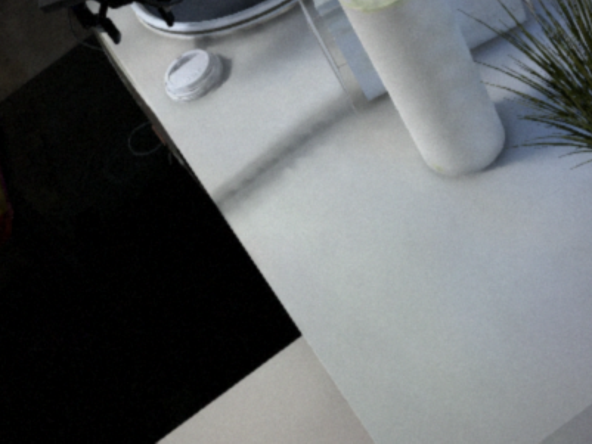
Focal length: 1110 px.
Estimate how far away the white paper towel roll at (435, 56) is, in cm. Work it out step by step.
True span ~ 10.0 cm
Endpoints: (383, 85), (464, 41)
Span in the image = sqrt((464 - 383)**2 + (85 - 41)**2) = 92 px
Depth = focal length * true span / span in the image = 1110 * 10.0 / 92 = 120.7 cm
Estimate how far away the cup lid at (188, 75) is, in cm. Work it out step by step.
True span ~ 8.9 cm
Endpoints: (169, 95), (211, 53)
Span in the image = sqrt((211 - 169)**2 + (95 - 53)**2) = 59 px
Depth = focal length * true span / span in the image = 1110 * 8.9 / 59 = 167.4 cm
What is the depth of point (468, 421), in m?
1.115
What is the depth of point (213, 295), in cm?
259.0
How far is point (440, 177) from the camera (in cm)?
132.7
